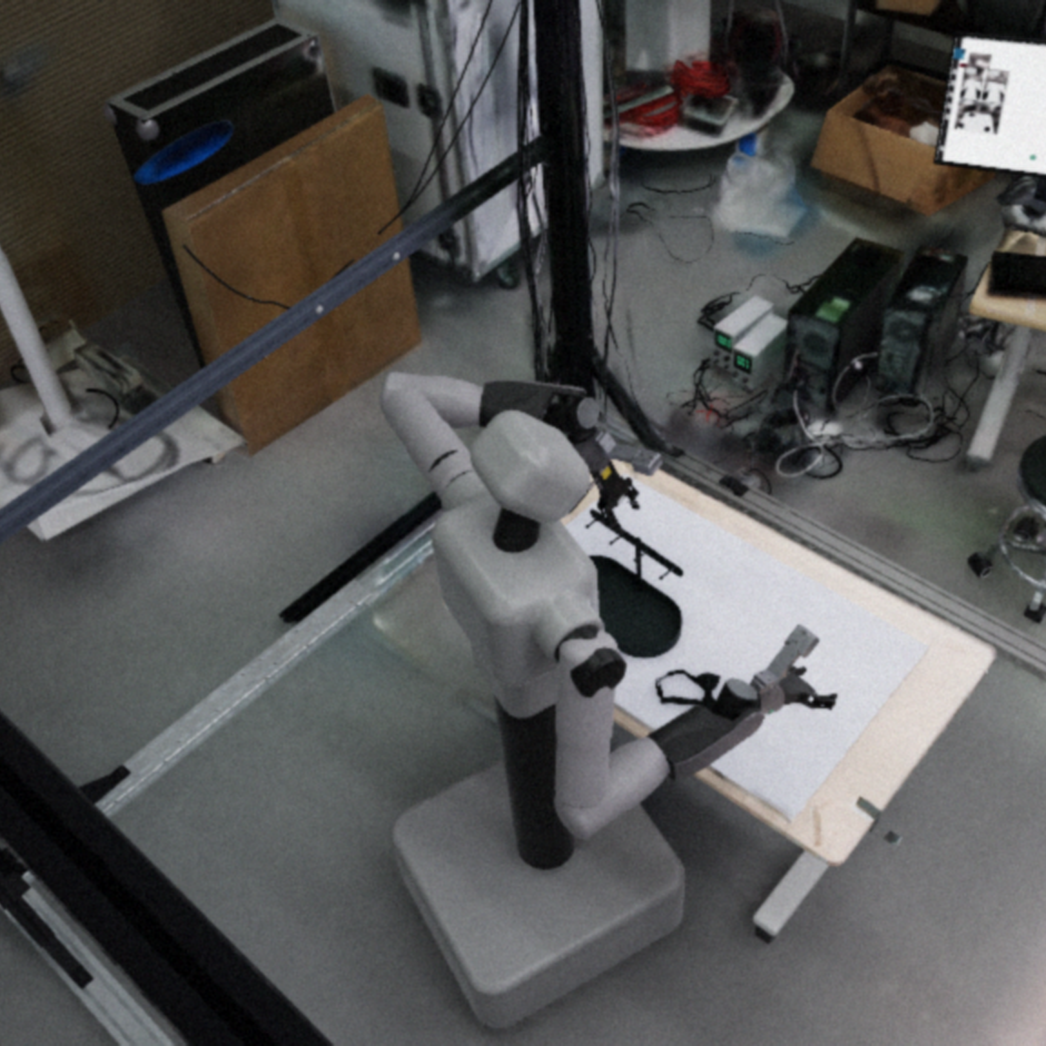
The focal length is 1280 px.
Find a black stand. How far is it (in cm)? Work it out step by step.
Pixel: (621, 591)
Endpoints: (630, 532), (652, 657)
Size in pixels = √((652 − 630)² + (657 − 532)²) = 127 px
True size ≈ 25.8 cm
Distance from the camera = focal length × true size / size in pixels = 1280 × 25.8 / 127 = 260.0 cm
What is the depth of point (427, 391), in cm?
238.2
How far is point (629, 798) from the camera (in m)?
2.076
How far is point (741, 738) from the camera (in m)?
2.160
